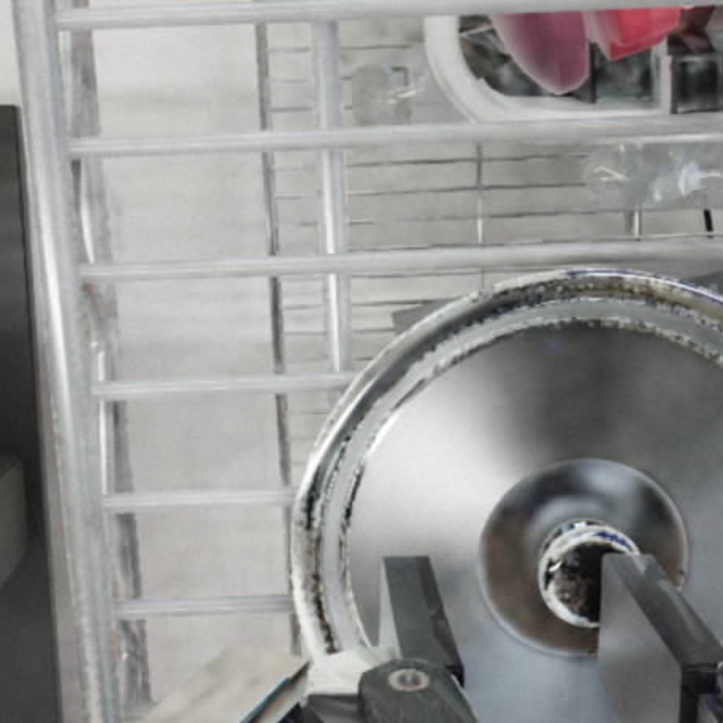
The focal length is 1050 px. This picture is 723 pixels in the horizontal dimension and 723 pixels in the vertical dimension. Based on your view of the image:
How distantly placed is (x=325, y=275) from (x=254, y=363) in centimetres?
73.2

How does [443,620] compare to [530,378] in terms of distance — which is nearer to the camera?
[443,620]

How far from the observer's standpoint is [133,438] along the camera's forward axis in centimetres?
91.4

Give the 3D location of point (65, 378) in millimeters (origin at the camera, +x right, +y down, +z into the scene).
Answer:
(-49, 3, 172)

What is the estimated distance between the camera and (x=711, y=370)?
6.88 inches

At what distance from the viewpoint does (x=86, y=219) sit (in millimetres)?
190

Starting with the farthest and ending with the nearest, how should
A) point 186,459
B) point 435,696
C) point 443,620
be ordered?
point 186,459 > point 443,620 > point 435,696

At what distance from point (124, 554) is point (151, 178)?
0.703 meters

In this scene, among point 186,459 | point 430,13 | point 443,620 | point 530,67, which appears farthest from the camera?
point 186,459

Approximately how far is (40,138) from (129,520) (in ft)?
0.251

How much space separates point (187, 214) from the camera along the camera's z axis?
875 mm

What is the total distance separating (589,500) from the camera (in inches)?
6.93

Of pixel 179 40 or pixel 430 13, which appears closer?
pixel 430 13

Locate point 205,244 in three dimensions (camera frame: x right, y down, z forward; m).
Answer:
(-0.131, -0.098, 0.880)

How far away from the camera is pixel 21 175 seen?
2.599 feet

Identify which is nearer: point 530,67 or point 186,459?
point 530,67

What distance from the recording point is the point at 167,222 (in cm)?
87.5

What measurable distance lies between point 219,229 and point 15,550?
1.003ft

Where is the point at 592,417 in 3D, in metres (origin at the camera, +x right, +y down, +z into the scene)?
(0.038, 0.009, 0.174)

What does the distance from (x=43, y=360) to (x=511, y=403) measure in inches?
30.77

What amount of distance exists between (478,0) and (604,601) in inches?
3.79

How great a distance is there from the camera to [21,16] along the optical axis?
0.160 m

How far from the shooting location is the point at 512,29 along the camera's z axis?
53.1 centimetres
